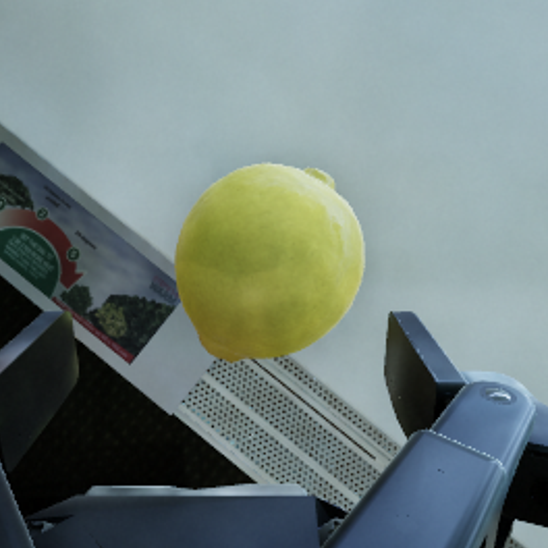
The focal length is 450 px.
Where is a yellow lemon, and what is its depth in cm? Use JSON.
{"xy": [270, 256], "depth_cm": 13.6}
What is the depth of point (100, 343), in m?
0.37
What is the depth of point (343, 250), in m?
0.14
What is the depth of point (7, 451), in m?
0.09
